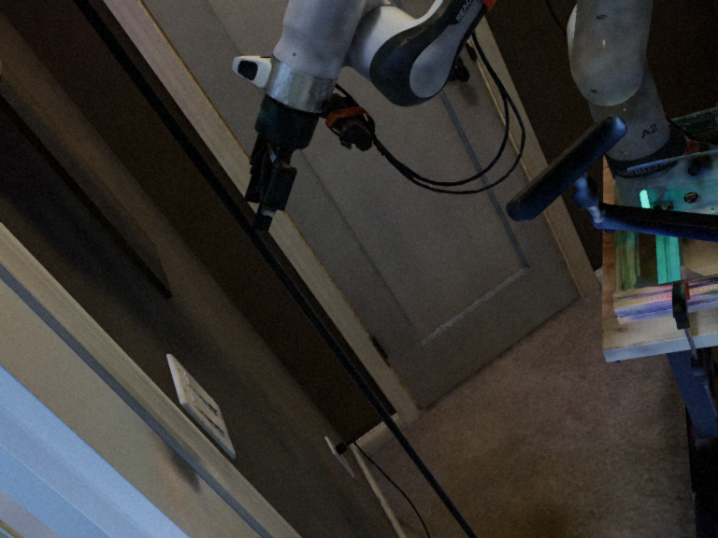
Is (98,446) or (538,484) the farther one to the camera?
(538,484)

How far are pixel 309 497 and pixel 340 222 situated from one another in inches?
36.39

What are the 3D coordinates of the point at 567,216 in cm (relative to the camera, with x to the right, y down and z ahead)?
(60.0, -15.2, 232.8)

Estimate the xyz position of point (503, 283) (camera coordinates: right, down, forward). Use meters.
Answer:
(0.424, 0.043, 2.382)

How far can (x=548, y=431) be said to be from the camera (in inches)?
86.71

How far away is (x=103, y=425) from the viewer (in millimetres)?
655

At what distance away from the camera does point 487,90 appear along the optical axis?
2082mm

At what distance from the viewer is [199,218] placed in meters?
1.94

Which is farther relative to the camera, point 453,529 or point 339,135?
point 453,529

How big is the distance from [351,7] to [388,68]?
8.5 centimetres

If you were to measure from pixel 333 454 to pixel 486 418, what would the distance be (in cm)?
57.5

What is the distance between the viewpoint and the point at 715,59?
2.28 m

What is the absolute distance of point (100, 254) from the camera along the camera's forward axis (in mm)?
1043

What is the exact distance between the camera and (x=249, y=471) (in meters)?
1.03

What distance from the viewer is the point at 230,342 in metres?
1.59

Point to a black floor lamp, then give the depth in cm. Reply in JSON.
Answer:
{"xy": [269, 260], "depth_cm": 112.9}

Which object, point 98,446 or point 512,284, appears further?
point 512,284

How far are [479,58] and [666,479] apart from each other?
1.12 m
